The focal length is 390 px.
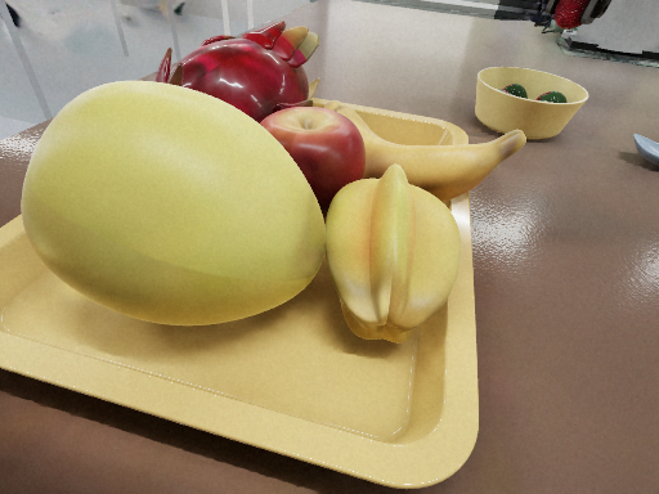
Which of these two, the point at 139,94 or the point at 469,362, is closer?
the point at 139,94

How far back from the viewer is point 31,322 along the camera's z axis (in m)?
0.204

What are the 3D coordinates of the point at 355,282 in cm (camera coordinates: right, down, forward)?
(1.3, 1.7, 18.4)

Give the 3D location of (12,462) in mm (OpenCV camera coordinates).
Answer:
(-127, 87, 155)

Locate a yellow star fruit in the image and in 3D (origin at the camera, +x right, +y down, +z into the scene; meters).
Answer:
[382, 247], at (0.025, 0.000, 0.180)

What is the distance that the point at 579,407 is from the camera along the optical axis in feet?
0.636

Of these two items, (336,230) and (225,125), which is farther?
(336,230)

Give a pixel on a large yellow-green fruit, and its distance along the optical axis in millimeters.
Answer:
[153,197], 137 millimeters

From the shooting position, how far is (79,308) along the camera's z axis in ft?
0.698

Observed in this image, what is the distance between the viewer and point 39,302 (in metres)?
0.214

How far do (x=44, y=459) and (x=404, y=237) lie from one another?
0.178m

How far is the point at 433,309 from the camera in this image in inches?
7.09

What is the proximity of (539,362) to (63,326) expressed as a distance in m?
0.257

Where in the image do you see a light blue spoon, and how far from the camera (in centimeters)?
(641, 142), 41.0 centimeters

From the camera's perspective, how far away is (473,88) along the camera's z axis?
21.81 inches

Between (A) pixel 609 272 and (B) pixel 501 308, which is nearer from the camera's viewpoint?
(B) pixel 501 308

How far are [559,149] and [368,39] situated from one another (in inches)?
17.93

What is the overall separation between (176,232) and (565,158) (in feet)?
1.343

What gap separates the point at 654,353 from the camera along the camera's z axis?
0.222 m

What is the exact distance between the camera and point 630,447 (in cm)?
18.0
